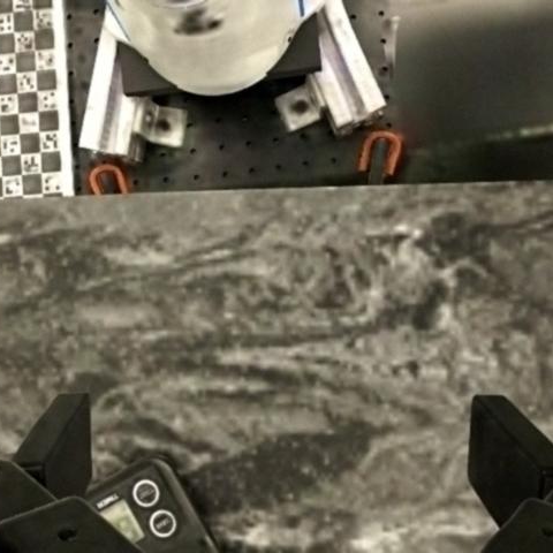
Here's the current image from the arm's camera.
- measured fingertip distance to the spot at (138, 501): 250 mm
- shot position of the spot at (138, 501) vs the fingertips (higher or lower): lower
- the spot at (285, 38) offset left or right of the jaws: right 27 mm
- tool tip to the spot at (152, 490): 245 mm
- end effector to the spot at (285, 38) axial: 417 mm
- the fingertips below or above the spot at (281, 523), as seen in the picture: above
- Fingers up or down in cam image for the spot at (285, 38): up
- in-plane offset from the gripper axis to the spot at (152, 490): left 60 mm / down 132 mm
